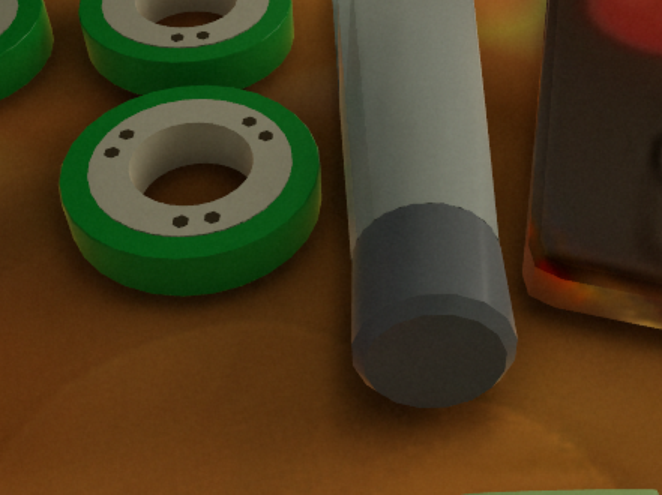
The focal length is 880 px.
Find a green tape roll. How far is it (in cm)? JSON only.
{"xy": [131, 228], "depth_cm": 16.8}
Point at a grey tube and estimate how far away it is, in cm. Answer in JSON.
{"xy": [397, 56], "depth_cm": 20.4}
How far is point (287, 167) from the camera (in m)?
0.181
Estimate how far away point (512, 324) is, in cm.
14.5
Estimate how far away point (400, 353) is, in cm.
14.2
